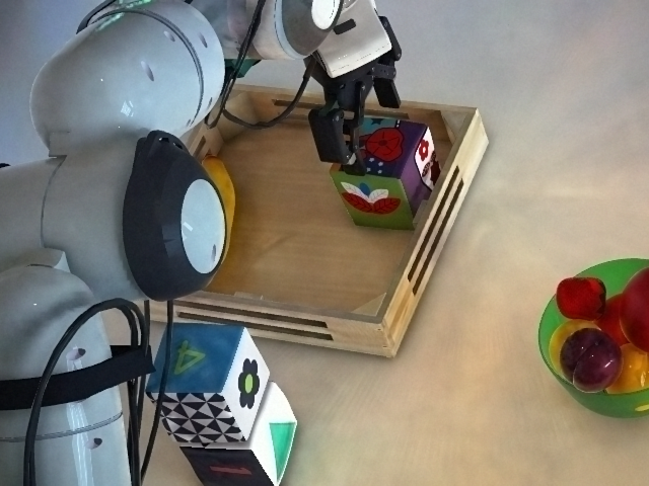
The spot at x=215, y=152 farther than the dark purple plum toy at x=588, y=352 by in meters? No need to be exact.

0.5 m.

Looking at this photo, is the spot at x=495, y=284 or the spot at x=112, y=469 farther from where the picture was taken?

The spot at x=495, y=284.

I'm checking: the small red fruit toy at x=589, y=308 further than 3 m from the camera? Answer yes or no.

No.

Work out how far the spot at x=215, y=152 is from the dark purple plum toy at x=588, y=352. Report lengths in meters. No need to be exact.

0.6 m.

What's the camera depth reading for the spot at x=580, y=328 in meters? No need to be exact.

1.9 m.

Guess how far the spot at x=309, y=264 is from the lens. Report lengths in meters. No need to be exact.

2.2 m.

